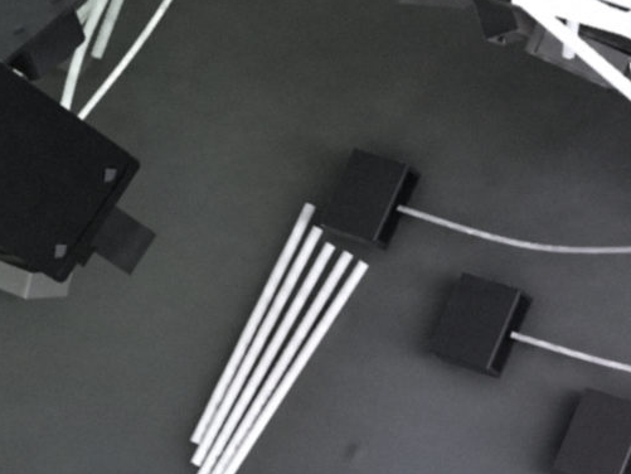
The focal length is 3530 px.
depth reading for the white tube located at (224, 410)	1.21 m
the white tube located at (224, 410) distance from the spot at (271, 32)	0.14 m
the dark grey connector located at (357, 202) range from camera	1.21 m
